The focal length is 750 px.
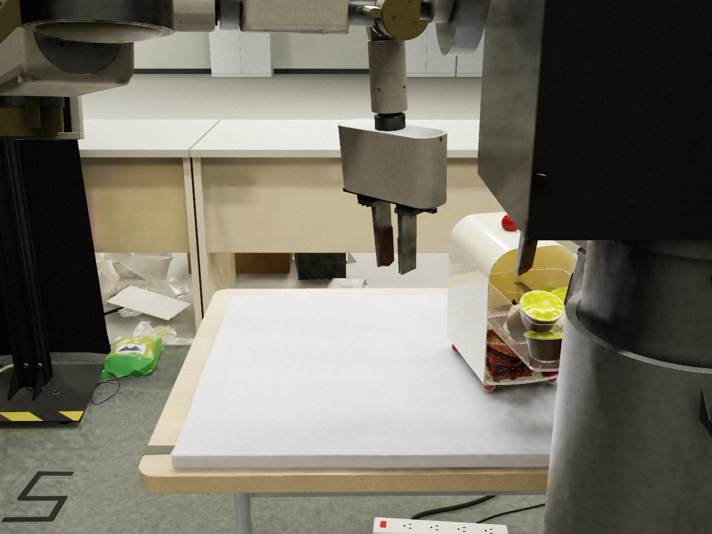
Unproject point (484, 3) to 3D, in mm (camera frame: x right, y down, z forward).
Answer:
(66, -135, 384)

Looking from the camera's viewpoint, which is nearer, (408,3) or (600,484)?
(600,484)

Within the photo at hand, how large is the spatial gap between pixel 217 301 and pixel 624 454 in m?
1.00

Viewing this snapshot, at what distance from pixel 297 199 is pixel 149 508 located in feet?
3.72

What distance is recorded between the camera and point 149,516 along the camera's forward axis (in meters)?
1.76

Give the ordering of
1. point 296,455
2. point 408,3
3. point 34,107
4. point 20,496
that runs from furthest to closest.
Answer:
point 20,496 → point 296,455 → point 408,3 → point 34,107

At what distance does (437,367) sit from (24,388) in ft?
5.35

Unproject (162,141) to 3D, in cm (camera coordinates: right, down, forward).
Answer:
(-66.3, -42.9, 256.5)

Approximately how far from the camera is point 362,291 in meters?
1.43

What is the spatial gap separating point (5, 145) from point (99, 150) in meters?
0.44

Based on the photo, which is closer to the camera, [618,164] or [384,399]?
[618,164]

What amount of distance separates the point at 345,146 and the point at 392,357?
0.36m

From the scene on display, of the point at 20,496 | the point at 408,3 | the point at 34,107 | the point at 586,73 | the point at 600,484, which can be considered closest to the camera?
the point at 586,73

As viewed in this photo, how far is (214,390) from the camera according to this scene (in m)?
1.03

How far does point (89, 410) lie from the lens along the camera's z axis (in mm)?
2215

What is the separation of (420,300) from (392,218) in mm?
1241

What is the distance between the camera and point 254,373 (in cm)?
107.9

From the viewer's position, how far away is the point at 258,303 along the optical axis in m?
1.32

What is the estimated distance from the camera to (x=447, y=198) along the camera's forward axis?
8.321 feet

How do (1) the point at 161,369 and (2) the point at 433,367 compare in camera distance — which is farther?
(1) the point at 161,369

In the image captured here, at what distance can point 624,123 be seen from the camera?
38.6cm

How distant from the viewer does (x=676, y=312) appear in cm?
45.0

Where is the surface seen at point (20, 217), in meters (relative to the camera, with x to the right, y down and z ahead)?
(-0.943, -0.138, 2.106)
